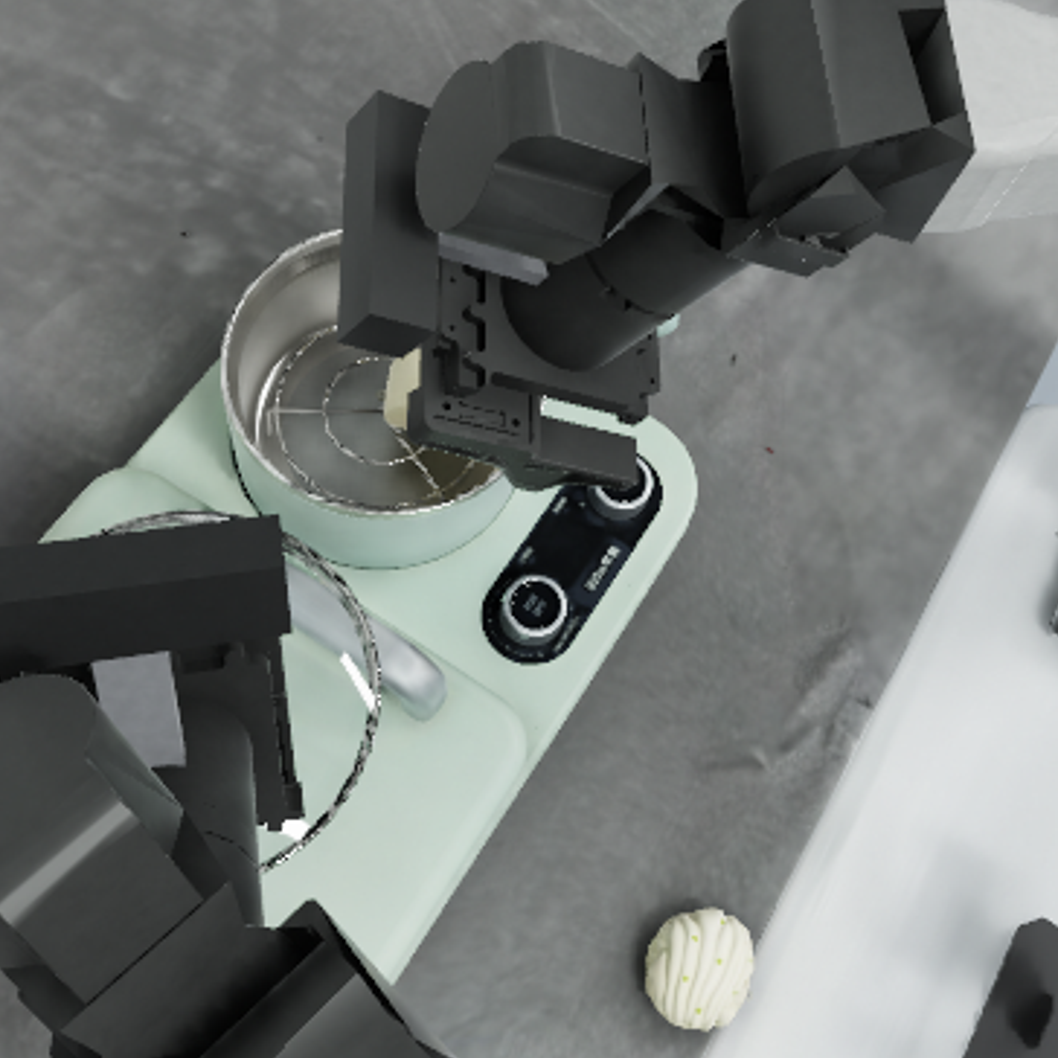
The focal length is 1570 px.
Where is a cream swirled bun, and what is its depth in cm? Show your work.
Pixel: (707, 949)
Opposite edges: (648, 969), (752, 969)
Apparent span = 752 - 648 = 104 px
Real span ≈ 5.3 cm
Distance = focal length × real span / apparent span = 1570 × 5.3 / 104 = 80.0 cm
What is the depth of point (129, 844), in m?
0.371
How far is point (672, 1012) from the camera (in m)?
0.779
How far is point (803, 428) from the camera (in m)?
0.955
